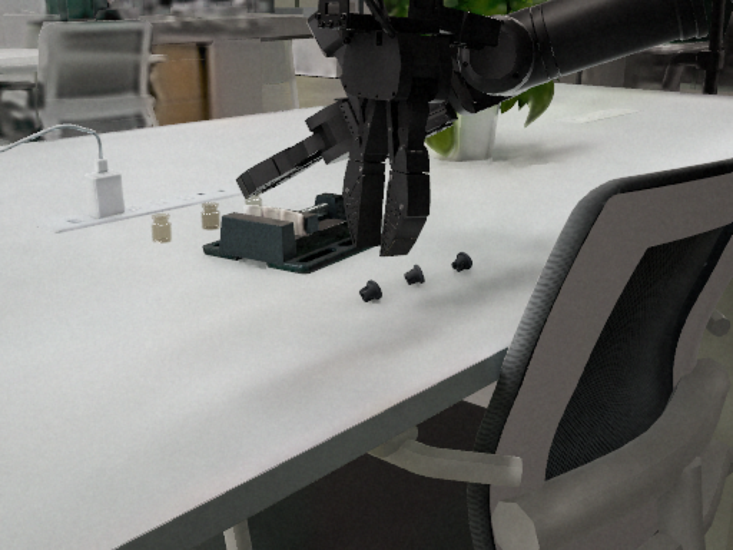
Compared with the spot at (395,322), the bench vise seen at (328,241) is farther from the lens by 199 millimeters.
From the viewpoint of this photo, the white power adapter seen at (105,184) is 1082 millimeters away.
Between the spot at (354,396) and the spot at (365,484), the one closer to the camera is the spot at (354,396).
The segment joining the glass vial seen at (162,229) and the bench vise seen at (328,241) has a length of 183 millimeters.
